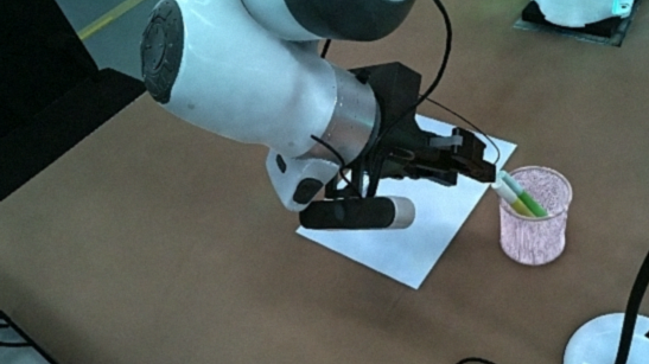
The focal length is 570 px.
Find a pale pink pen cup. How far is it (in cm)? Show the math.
Pixel: (519, 246)
Edges: (534, 166), (534, 265)
Size in pixels = 265 - 166 = 99 px
True size ≈ 12.9 cm
Distance from the camera = focal length · true size / size in pixels = 570 · 12.9 / 99 = 74.3 cm
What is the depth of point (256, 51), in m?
0.403
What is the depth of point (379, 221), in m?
0.479
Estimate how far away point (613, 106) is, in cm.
91.1
